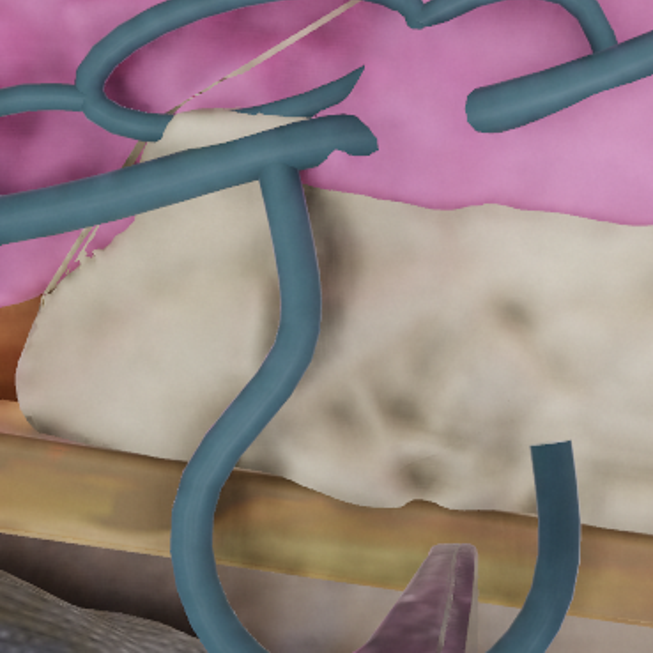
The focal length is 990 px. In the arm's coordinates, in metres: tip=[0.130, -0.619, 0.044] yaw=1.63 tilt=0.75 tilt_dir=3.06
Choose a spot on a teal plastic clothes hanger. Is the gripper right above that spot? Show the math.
Teal plastic clothes hanger: pixel (41, 211)
Going straight down, the gripper lands at: (494, 459)
Offset right in the image: about -0.069 m
Offset up in the image: about 0.038 m
Image right, in the arm's axes = (cos(yaw), sin(yaw)) = (cos(1.63), sin(1.63)) = (-0.059, 0.998)
Image up, in the arm's axes = (-sin(yaw), cos(yaw)) = (-0.998, -0.059)
Move = offset right * image right + offset up * image up = -0.069 * (-0.059, 0.998) + 0.038 * (-0.998, -0.059) = (-0.034, -0.071) m
Goal = tip + move = (0.130, -0.619) + (-0.034, -0.071) = (0.096, -0.690) m
Length of the move = sqrt((-0.034)^2 + (-0.071)^2) = 0.079 m
Lined up (within 0.02 m)? 0.079 >= 0.02, so no
